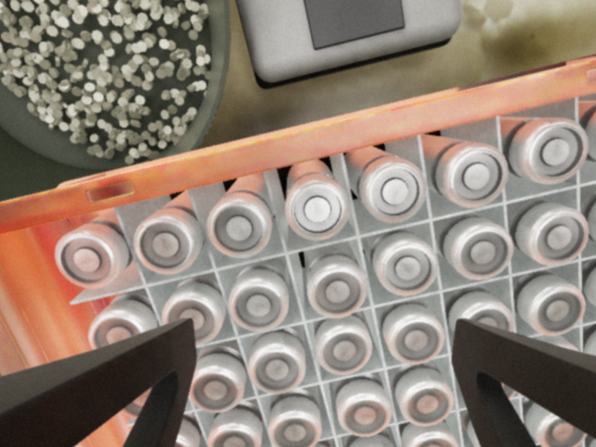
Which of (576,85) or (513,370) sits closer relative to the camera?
(513,370)

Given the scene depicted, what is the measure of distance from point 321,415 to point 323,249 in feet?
0.408

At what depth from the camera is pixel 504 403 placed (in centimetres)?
8.4

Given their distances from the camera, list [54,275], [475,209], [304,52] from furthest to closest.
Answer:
1. [304,52]
2. [54,275]
3. [475,209]

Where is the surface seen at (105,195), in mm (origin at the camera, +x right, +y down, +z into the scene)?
(-97, -14, 191)

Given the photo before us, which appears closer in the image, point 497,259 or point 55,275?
point 497,259

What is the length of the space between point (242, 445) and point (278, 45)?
767 millimetres

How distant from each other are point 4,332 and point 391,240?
0.681 ft

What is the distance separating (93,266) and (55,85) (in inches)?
37.23

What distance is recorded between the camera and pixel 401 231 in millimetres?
212

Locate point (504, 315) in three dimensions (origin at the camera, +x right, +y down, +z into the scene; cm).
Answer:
(11.6, 5.1, 20.5)

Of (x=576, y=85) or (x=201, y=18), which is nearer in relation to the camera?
(x=576, y=85)

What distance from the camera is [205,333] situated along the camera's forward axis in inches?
8.19

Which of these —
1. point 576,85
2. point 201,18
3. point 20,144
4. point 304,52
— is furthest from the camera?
point 20,144

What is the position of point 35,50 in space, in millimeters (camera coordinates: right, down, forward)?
(-666, -440, 960)

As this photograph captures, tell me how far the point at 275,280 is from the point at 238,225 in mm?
37

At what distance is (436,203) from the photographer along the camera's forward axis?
0.222 meters

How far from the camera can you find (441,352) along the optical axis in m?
0.227

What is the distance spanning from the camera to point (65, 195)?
0.176 meters

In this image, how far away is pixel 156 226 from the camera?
0.629ft

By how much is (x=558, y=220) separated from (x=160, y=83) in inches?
39.63

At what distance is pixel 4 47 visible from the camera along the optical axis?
0.958 metres

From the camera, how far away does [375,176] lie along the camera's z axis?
7.14 inches
